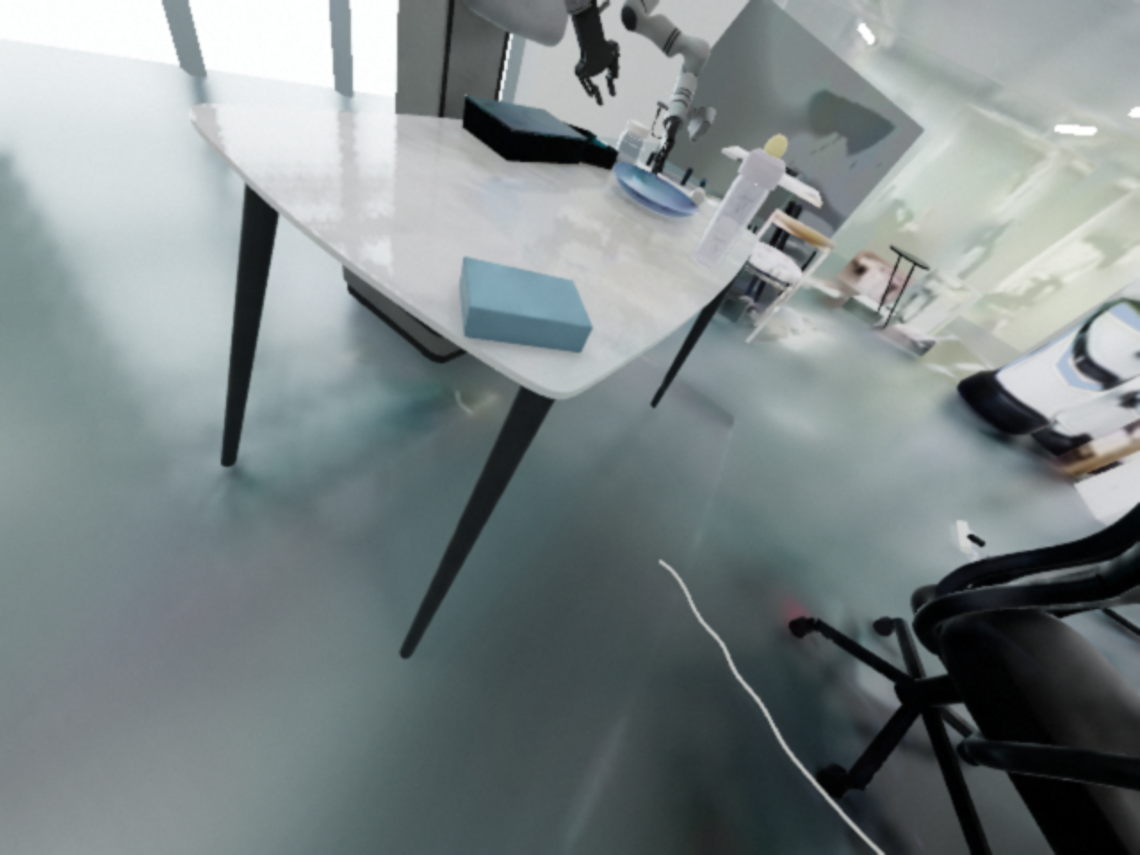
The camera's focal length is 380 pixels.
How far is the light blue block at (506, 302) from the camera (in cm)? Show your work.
True span ≈ 14.1 cm
Edges: (459, 296), (587, 314)
Apparent span = √((587 − 459)² + (314 − 296)²) = 129 px
Depth = focal length × true span ÷ apparent span = 380 × 14.1 ÷ 129 = 41.5 cm
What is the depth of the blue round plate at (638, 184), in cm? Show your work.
True span ≈ 24.0 cm
Edges: (613, 172), (695, 213)
Apparent span = √((695 − 613)² + (213 − 172)²) = 92 px
Depth = focal length × true span ÷ apparent span = 380 × 24.0 ÷ 92 = 99.1 cm
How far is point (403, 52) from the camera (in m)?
0.940
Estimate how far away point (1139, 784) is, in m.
0.571
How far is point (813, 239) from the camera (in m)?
2.041
